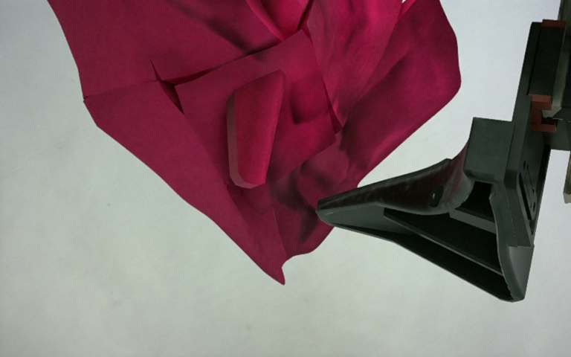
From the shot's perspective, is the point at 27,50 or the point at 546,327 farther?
the point at 27,50

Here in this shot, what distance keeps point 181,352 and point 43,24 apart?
0.681 feet

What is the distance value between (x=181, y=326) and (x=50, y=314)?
6.6 cm

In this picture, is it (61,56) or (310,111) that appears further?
(61,56)

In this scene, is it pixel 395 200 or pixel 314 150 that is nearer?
pixel 395 200

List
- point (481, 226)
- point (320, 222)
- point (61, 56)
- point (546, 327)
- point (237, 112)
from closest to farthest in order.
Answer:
point (481, 226)
point (237, 112)
point (320, 222)
point (546, 327)
point (61, 56)

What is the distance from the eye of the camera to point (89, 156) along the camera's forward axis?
1.092m

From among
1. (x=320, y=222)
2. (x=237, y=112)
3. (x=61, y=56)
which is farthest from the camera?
(x=61, y=56)

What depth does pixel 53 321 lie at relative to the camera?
1048 millimetres

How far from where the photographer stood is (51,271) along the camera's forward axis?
106.1 cm

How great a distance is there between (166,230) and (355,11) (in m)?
0.335

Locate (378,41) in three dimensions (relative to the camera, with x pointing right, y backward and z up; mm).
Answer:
(35, -776, 51)

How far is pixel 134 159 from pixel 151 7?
372 mm

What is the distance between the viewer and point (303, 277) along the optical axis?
105.8 cm

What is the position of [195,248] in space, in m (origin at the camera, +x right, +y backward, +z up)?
(-0.046, -1.066, -0.036)

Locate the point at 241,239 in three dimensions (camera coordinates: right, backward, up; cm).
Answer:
(-1.6, -77.4, -2.3)

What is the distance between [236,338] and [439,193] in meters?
0.360

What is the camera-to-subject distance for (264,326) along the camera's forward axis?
104.6 cm

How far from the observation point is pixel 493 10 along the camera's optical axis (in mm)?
1131

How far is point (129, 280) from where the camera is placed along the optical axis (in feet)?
3.472

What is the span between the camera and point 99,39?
29.49 inches

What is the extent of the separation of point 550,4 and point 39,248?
0.307 meters

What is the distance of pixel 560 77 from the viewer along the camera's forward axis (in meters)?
0.673
